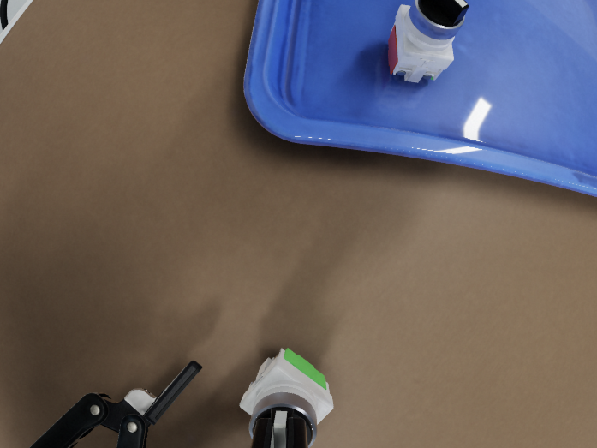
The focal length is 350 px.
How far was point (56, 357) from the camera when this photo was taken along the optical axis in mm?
191

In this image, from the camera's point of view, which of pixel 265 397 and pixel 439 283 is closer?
pixel 265 397

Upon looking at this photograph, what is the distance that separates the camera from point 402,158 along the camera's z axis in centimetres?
19.8

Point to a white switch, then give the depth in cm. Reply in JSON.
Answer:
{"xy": [422, 35], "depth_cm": 15.1}

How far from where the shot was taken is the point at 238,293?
7.62 inches

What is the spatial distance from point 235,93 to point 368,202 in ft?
0.34

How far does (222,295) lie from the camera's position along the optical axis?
0.19 meters

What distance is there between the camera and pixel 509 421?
18.6 cm

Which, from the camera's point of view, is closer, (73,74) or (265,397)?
(265,397)

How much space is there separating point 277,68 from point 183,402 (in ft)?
0.69

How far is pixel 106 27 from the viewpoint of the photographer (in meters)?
0.21

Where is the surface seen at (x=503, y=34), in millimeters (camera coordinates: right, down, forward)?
(152, -144, 201)

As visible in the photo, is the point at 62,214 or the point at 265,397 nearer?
the point at 265,397

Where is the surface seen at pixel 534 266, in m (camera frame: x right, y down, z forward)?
(0.157, 0.026, 0.193)

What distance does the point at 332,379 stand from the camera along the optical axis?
0.19 metres

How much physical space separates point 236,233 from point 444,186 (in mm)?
127

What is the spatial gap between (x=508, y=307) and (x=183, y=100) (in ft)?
0.81

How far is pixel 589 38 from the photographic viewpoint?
7.95 inches
